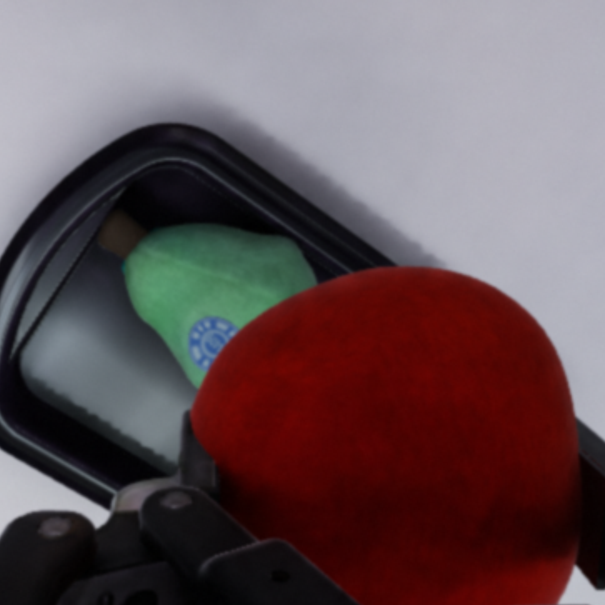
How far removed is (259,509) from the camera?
127mm

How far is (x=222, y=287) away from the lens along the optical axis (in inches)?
10.59

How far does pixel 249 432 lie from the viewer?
13.0 centimetres

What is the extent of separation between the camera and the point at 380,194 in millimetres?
331

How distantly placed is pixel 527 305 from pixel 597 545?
0.753 ft

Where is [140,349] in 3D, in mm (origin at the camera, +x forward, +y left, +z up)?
(324, 71, -21)

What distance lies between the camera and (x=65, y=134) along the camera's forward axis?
0.296 meters

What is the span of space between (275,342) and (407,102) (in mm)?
211

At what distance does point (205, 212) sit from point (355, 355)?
0.649ft

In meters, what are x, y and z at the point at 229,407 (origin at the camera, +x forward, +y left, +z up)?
(0.136, 0.014, -0.019)

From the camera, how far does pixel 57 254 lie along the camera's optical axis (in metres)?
0.282

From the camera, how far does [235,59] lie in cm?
30.3

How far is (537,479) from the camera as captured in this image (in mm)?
128

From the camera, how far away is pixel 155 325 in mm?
282

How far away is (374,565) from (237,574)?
0.113 feet

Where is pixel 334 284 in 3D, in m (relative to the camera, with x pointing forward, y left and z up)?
(0.150, -0.005, 0.003)

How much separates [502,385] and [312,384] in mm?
30
